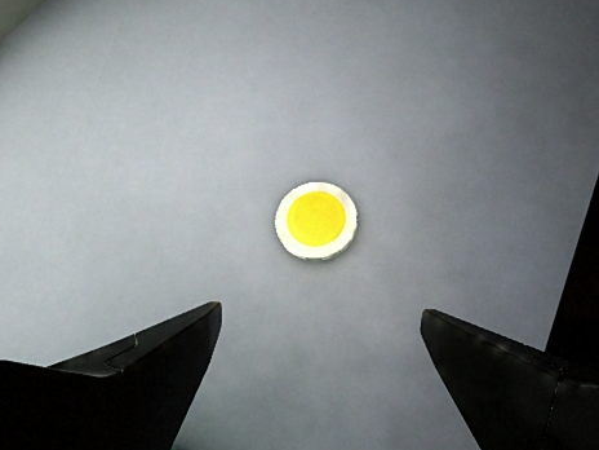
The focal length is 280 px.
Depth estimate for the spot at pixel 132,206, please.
Its depth is about 23.0 centimetres.

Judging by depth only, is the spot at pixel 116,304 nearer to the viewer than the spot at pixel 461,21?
yes

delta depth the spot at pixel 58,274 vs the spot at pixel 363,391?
My estimate is 6.2 centimetres.

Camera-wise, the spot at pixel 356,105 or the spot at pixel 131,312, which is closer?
The spot at pixel 131,312 is the nearer one.

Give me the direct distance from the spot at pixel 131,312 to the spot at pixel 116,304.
roughly 1.3 centimetres

